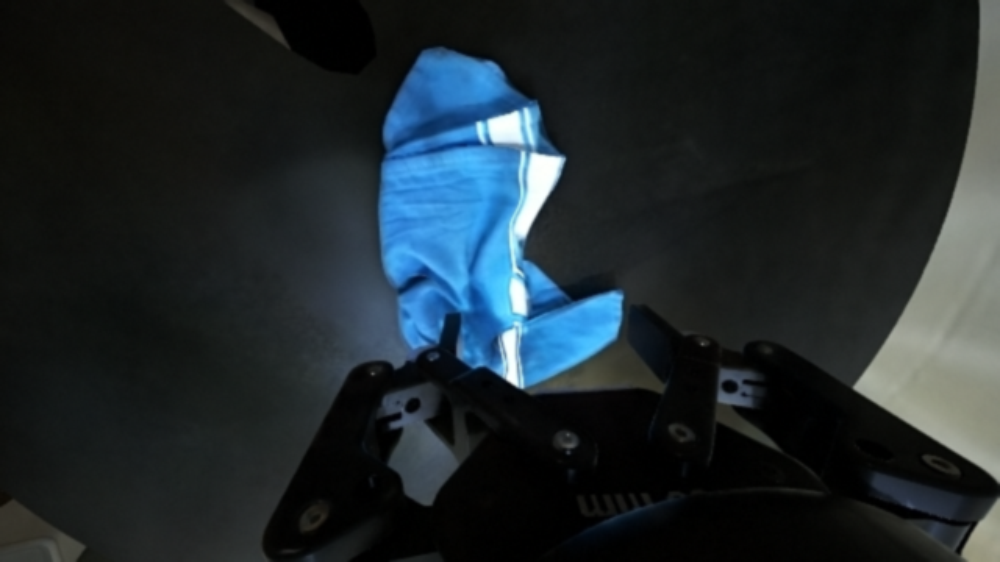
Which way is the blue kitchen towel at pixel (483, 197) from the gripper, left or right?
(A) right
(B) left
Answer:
(B) left
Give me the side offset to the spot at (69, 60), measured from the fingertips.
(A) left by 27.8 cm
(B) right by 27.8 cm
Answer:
(A) left by 27.8 cm
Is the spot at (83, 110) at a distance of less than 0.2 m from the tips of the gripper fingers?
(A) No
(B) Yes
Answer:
(A) No
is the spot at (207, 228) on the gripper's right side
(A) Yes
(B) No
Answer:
(B) No
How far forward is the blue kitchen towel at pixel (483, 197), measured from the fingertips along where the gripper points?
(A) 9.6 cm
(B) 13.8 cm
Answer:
(A) 9.6 cm
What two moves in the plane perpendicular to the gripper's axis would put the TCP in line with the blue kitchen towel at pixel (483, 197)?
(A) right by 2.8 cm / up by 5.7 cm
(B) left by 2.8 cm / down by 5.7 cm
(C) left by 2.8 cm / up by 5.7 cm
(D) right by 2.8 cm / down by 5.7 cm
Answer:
(C) left by 2.8 cm / up by 5.7 cm
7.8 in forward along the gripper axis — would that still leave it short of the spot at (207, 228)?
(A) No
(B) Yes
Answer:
(A) No
